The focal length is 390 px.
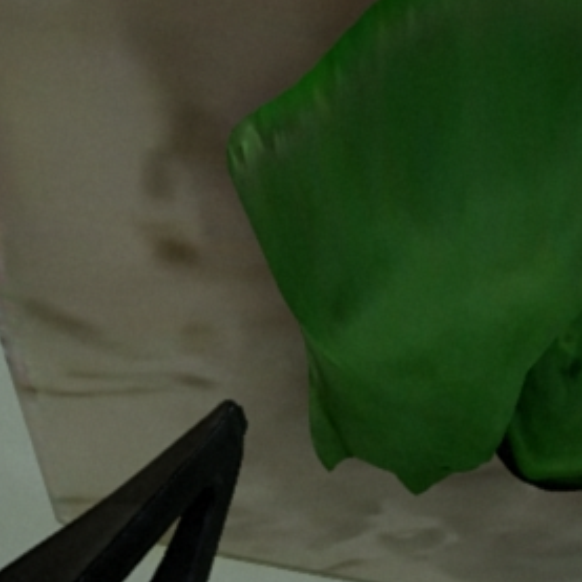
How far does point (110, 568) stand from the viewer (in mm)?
71

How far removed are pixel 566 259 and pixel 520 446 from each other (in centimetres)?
7.9

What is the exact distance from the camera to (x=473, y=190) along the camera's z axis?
7.5 centimetres

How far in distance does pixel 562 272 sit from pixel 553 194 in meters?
0.02

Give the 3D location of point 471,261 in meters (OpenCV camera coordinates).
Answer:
(0.042, -0.007, 0.082)

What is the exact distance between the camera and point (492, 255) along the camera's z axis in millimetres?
79

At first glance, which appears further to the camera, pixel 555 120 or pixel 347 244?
pixel 347 244

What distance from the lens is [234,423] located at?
0.351 ft

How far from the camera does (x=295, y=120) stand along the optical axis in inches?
3.94

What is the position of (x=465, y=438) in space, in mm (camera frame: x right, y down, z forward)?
(55, 45, 111)

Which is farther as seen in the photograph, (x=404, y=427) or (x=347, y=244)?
(x=404, y=427)

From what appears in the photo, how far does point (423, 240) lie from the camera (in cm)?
8.6

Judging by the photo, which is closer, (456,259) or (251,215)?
(456,259)

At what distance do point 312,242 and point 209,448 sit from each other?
0.177 ft

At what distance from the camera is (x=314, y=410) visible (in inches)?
6.23

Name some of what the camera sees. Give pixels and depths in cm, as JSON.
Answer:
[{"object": "green cloth", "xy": [557, 215], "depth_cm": 7.1}]

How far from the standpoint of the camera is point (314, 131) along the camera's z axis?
0.10 metres

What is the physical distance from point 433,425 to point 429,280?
5.2cm
